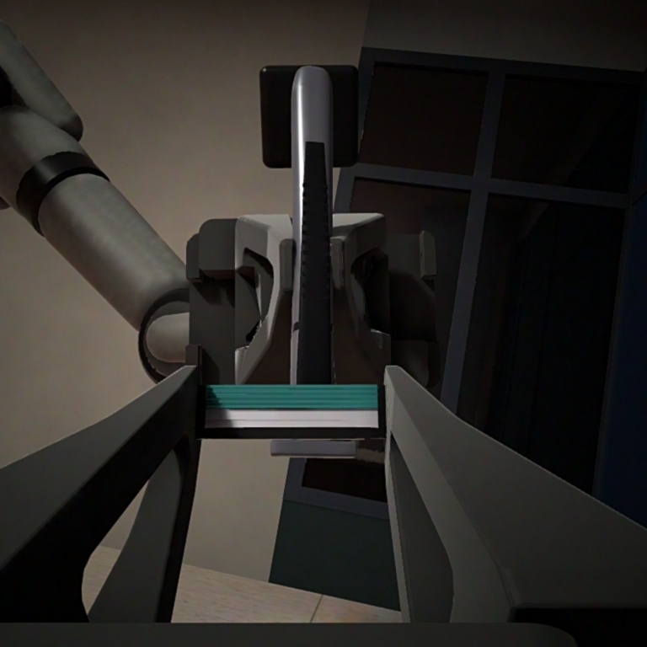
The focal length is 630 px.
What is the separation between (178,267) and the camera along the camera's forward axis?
407mm

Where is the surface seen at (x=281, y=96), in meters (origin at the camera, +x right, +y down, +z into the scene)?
(-0.017, -0.095, 0.261)

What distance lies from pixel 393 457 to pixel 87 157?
1.354 feet

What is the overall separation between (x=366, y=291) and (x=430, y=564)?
0.448ft

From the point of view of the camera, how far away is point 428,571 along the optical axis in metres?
0.107

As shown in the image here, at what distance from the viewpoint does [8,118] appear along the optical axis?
1.471ft

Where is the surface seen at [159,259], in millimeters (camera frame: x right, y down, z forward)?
(-106, -42, 404)

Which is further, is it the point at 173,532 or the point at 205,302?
the point at 205,302

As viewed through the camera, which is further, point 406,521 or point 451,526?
point 406,521

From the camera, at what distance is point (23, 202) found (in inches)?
17.12

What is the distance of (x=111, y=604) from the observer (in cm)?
10.4

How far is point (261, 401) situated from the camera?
12.7 centimetres

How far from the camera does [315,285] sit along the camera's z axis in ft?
0.528

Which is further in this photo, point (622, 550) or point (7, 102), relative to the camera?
point (7, 102)

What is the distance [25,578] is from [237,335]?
6.77 inches

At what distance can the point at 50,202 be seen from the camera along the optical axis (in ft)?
1.385

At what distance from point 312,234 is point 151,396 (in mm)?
74

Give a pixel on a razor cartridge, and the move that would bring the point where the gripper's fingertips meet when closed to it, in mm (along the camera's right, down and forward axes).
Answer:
(328, 409), offset (8, 3, -5)
